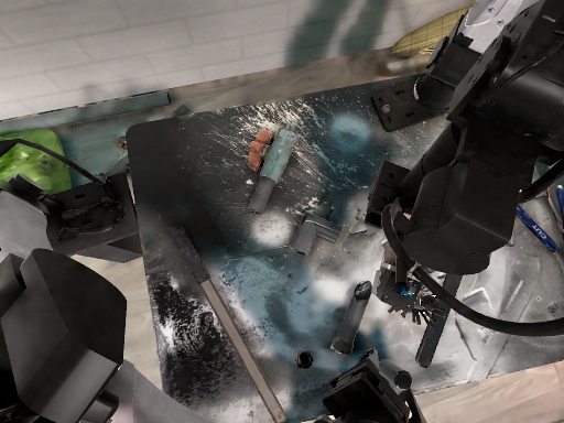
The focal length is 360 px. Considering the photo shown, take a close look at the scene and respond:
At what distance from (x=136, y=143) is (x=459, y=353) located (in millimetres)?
560

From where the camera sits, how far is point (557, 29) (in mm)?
197

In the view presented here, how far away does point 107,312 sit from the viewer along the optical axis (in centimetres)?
19.4

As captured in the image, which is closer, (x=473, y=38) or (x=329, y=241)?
(x=473, y=38)

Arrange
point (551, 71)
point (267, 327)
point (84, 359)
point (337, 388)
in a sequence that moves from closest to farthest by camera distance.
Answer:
point (84, 359) < point (551, 71) < point (337, 388) < point (267, 327)

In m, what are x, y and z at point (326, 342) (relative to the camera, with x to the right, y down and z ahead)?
(0.062, 0.180, 0.494)

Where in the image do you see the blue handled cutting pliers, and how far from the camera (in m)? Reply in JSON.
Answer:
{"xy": [530, 224], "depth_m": 0.527}

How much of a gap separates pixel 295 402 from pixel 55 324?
1.315 ft

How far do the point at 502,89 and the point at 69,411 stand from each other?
0.893 feet

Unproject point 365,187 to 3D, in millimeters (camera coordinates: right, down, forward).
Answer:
(126, -36, 543)

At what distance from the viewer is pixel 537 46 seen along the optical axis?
0.201 meters

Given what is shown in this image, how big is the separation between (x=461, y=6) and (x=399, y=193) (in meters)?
0.732

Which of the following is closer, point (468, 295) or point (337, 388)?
point (337, 388)

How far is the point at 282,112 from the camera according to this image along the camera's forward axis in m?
0.565

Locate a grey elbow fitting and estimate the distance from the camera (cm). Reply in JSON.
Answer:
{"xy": [315, 227], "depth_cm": 50.0}

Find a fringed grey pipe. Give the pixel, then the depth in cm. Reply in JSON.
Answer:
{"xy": [430, 305], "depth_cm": 44.7}

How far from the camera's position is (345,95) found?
0.575 metres

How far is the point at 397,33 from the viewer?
88.4 centimetres

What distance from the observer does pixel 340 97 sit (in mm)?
574

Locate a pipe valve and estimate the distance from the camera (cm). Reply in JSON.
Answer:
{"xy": [289, 136], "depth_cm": 52.3}

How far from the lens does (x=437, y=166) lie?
29.3cm
